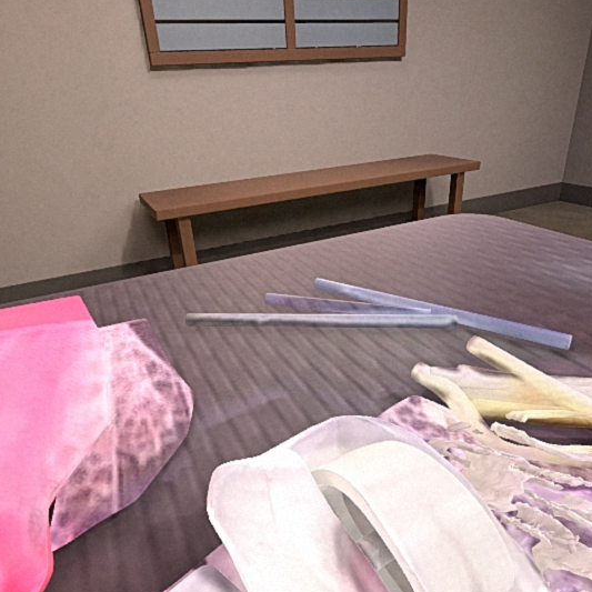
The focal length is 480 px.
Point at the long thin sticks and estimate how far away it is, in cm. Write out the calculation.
Pixel: (194, 321)
Endpoints: (185, 320), (457, 321)
Size in the image = √((457 - 185)² + (321 - 320)²) = 272 px
Physical size ≈ 15.5 cm
Depth = focal length · physical size / size in the image = 480 · 15.5 / 272 = 27.4 cm
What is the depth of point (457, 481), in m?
0.097
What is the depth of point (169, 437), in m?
0.183
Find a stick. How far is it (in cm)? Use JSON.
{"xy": [542, 338], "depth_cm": 24.2}
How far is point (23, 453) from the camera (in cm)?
13.1
